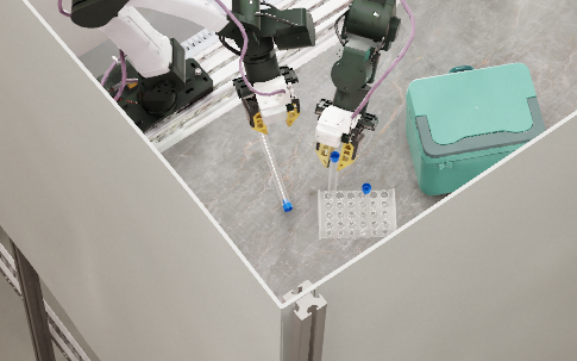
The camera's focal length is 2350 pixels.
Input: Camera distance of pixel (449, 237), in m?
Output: About 3.06m from the camera.
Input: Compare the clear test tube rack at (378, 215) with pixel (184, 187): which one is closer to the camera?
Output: Pixel (184, 187) is closer.
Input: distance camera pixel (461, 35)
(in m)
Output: Roughly 4.16m from the viewpoint.
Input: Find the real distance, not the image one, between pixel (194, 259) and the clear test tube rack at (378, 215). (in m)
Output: Looks like 0.87m.
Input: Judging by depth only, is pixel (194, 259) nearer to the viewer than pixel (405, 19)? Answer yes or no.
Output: Yes.
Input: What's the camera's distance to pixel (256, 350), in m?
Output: About 3.08m from the camera.
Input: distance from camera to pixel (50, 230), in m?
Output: Estimated at 3.78m.
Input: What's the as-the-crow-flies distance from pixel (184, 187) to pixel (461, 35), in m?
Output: Close to 1.31m.
